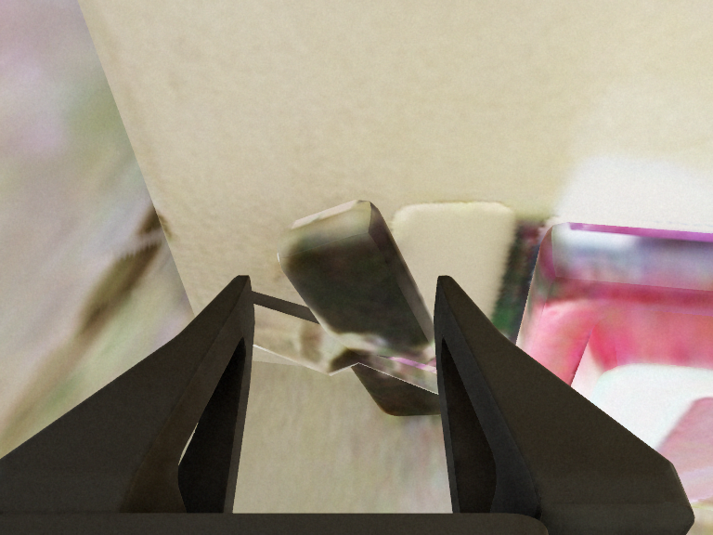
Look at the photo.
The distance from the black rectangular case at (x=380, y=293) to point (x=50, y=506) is 3.5 in.
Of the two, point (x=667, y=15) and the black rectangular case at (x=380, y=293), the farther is the black rectangular case at (x=380, y=293).
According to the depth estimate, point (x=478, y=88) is 4.7 in from the camera.
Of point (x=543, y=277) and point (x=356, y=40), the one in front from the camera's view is point (x=356, y=40).
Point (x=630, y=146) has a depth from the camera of 4.9 in.
